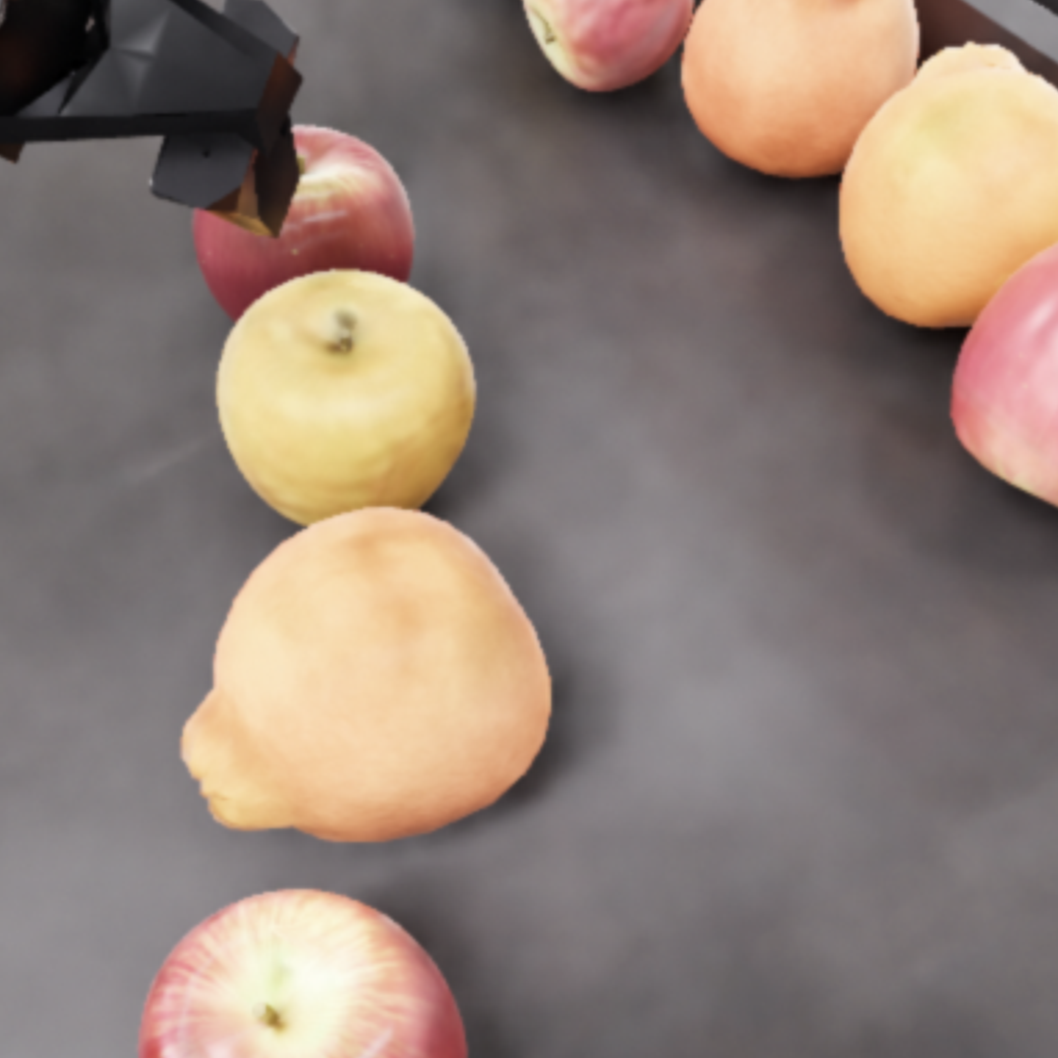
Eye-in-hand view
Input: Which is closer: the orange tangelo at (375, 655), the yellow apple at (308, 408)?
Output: orange tangelo
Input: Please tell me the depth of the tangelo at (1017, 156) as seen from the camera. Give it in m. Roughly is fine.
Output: 0.53
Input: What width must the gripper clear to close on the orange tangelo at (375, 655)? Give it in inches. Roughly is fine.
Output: 4
